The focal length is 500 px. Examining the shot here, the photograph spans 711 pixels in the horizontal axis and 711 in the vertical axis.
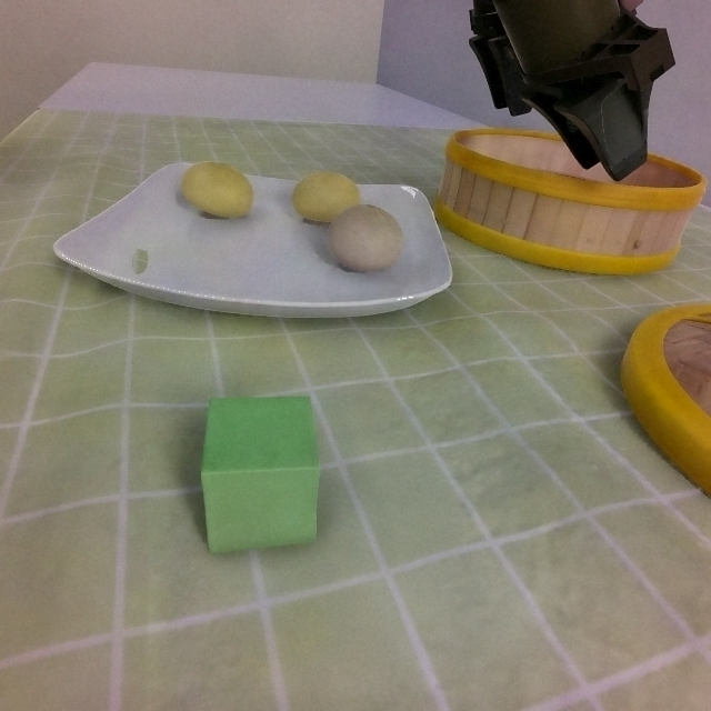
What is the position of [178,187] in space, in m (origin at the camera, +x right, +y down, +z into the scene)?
(-0.150, -0.142, 0.421)

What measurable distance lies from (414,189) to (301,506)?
1.144ft

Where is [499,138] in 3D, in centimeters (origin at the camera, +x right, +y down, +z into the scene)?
(15.2, -23.0, 52.7)

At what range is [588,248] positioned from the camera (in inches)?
14.87

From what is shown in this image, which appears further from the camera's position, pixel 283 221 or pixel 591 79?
pixel 283 221

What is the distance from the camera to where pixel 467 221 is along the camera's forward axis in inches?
16.41

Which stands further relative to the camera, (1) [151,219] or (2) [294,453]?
(1) [151,219]

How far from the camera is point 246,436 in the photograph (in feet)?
0.501

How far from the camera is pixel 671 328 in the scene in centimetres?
28.2

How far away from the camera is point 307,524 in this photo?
159mm

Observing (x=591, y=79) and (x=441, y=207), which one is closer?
(x=591, y=79)

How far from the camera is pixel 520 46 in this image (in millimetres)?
291

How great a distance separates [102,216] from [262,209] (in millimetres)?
129

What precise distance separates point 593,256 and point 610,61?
15.4cm

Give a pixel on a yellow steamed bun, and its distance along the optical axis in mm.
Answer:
(312, 194), 378 mm

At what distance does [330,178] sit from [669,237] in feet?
0.881

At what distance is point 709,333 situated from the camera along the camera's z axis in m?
0.269

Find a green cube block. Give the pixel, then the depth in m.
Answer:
(241,443), 0.150 m

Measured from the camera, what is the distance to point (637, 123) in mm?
311

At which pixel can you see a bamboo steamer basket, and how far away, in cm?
(522, 219), 38.4 cm
